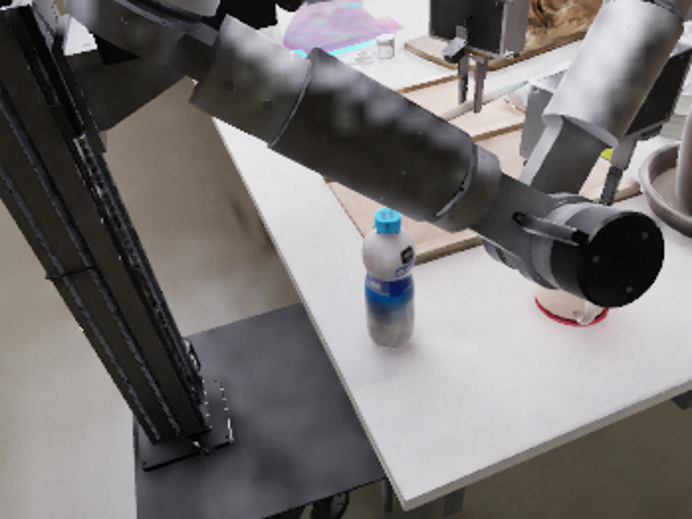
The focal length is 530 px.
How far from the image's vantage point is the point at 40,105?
1.857 feet

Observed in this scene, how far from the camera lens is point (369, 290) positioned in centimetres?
65.8

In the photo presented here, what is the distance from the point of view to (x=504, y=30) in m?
0.762

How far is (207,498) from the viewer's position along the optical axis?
38.96 inches

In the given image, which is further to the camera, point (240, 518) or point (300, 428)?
point (300, 428)

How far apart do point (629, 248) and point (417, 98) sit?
38.46 inches

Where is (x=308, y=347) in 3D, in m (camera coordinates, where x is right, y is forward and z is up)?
(-0.091, 1.248, -0.209)

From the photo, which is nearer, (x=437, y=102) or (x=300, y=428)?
(x=300, y=428)

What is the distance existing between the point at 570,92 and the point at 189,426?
0.887 m

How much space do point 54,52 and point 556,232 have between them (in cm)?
52.5

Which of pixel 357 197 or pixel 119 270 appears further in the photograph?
pixel 357 197

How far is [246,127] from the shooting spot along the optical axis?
0.308m

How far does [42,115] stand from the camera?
573mm

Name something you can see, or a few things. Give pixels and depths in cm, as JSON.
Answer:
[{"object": "plastic drink bottle", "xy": [391, 317], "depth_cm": 67.0}]

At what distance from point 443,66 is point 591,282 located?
1146 mm

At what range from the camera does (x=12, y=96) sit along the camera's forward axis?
1.803 feet

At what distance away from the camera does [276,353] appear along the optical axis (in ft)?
4.068

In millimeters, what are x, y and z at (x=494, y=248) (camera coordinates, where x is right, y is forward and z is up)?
(115, 430, 8)
